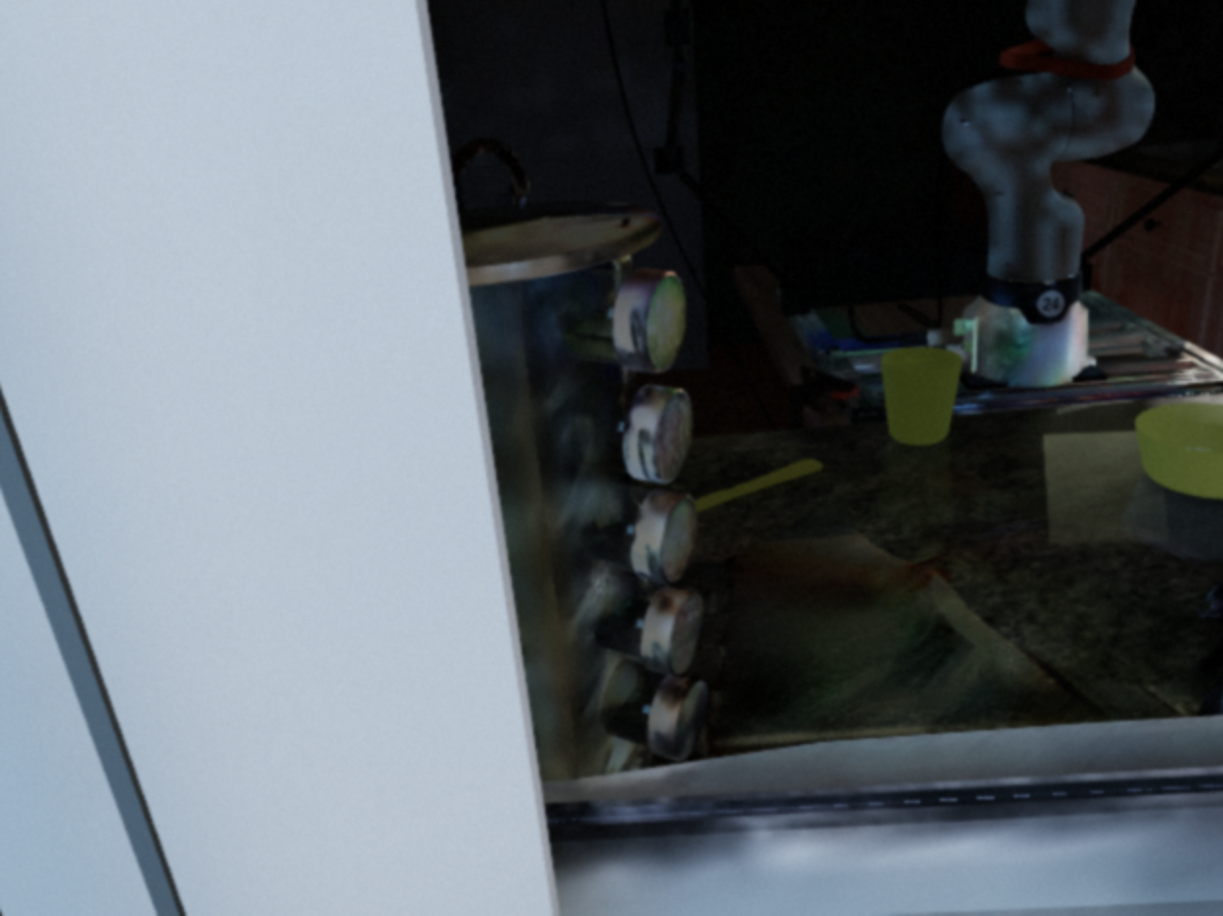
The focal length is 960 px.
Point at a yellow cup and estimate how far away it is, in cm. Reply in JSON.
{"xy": [919, 409], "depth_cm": 94.8}
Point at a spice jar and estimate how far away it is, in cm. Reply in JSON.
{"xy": [643, 704], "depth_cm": 51.7}
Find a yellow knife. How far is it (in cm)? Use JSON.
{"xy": [762, 483], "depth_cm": 91.8}
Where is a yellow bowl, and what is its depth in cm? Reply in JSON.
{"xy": [1206, 444], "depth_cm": 88.1}
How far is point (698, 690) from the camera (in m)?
0.53
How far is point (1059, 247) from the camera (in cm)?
121.2
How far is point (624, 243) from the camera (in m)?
0.41
